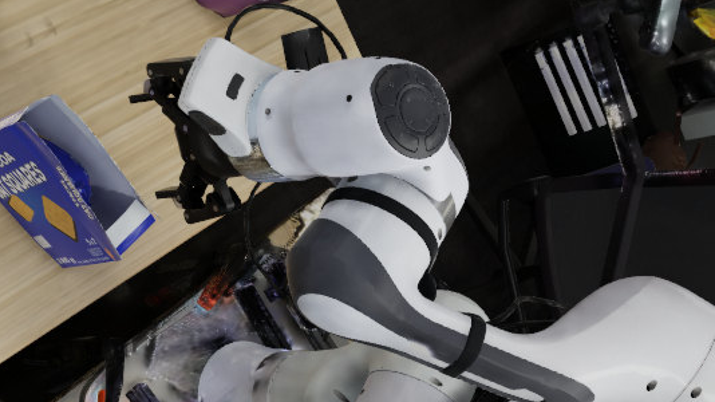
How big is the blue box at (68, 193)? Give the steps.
Real size ≈ 19.5 cm
Edges: (4, 117), (120, 255)
Size in pixels = √((120 − 4)² + (255 − 117)²) = 180 px
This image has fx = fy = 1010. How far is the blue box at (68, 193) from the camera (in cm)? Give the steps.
Distance from the camera = focal length × real size ÷ size in pixels = 1010 × 19.5 ÷ 180 = 109.4 cm
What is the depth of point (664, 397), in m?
0.775
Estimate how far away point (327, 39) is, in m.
1.448
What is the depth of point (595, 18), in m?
1.401
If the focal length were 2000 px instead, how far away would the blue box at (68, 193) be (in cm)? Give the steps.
Distance from the camera = focal length × real size ÷ size in pixels = 2000 × 19.5 ÷ 180 = 216.7 cm
